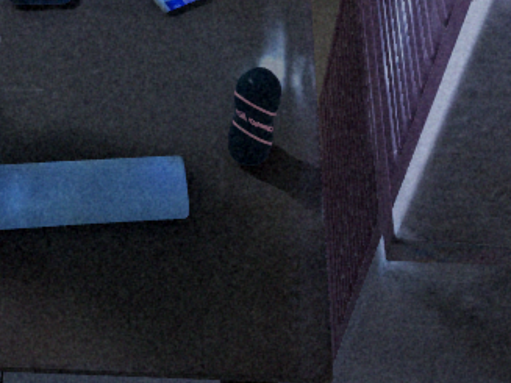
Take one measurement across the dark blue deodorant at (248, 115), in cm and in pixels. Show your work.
True size ≈ 3.3 cm
Opposite edges: (234, 113), (273, 119)
Size in pixels = √((273 - 234)² + (119 - 113)²) = 39 px
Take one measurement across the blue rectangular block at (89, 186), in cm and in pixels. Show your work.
True size ≈ 5.8 cm
Opposite edges: (88, 159), (92, 223)
Size in pixels = √((92 - 88)² + (223 - 159)²) = 64 px
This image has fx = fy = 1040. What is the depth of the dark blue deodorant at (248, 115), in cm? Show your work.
Distance from the camera = focal length × true size / size in pixels = 1040 × 3.3 / 39 = 88.0 cm
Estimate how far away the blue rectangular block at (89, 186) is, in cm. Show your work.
Distance from the camera = focal length × true size / size in pixels = 1040 × 5.8 / 64 = 94.2 cm
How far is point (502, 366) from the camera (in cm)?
112.4
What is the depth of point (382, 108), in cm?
101.3
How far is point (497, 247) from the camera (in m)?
0.926
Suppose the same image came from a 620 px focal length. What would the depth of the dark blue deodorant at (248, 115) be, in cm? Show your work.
Distance from the camera = focal length × true size / size in pixels = 620 × 3.3 / 39 = 52.5 cm
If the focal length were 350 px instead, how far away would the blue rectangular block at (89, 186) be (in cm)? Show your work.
Distance from the camera = focal length × true size / size in pixels = 350 × 5.8 / 64 = 31.7 cm
